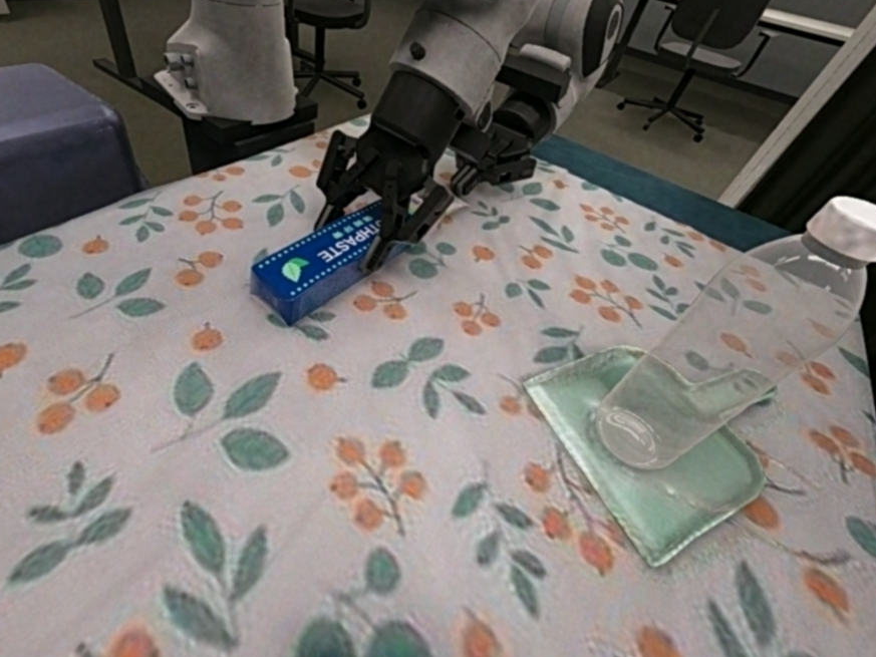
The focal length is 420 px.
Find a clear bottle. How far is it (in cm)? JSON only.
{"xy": [778, 282], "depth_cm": 20.0}
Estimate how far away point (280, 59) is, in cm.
57.5
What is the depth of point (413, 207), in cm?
45.1
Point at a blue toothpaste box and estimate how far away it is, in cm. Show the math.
Pixel: (322, 251)
Opposite edges: (308, 234), (344, 290)
Size in the image = sqrt((344 - 308)**2 + (290 - 234)**2) = 67 px
Real size ~ 6.1 cm
Depth = focal length * real size / size in the image = 420 * 6.1 / 67 = 38.2 cm
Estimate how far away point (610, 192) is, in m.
0.639
